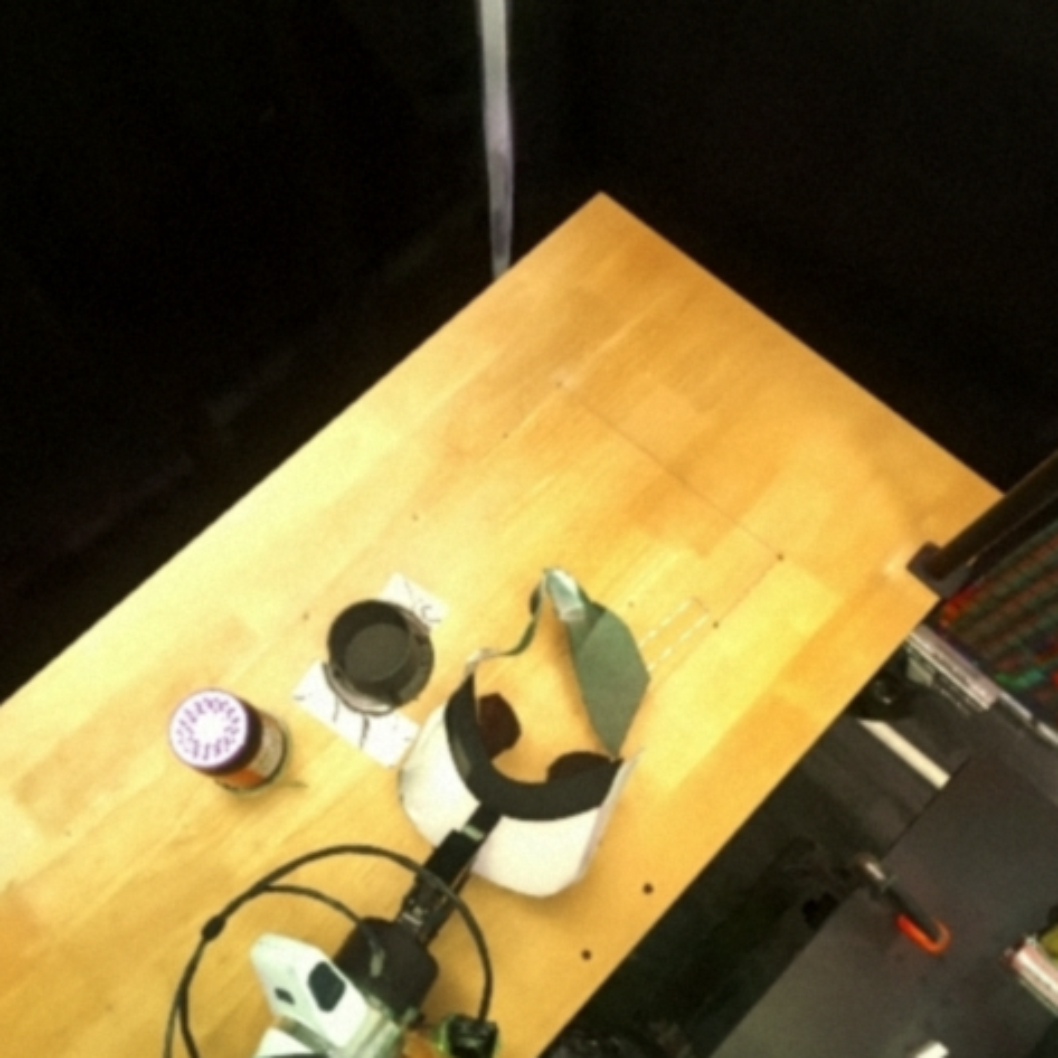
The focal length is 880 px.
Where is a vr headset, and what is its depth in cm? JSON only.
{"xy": [540, 835], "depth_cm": 73.2}
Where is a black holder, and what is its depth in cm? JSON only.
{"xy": [363, 698], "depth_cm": 86.1}
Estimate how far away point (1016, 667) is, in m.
1.524
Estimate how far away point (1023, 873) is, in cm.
82.4
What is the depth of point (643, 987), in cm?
157.1
